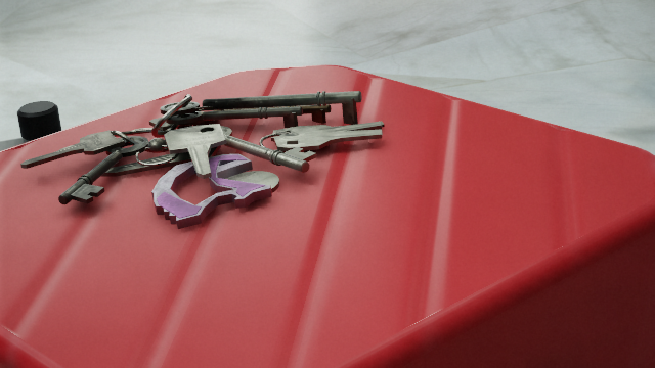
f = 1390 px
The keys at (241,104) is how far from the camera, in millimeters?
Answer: The keys at (241,104) has a depth from the camera of 646 millimetres.
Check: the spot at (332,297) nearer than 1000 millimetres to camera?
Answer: yes
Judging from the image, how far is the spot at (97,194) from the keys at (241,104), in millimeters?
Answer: The keys at (241,104) lies at a distance from the spot at (97,194) of about 98 millimetres.
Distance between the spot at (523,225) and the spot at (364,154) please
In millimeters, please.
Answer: distance from the spot at (523,225) to the spot at (364,154) is roughly 103 millimetres
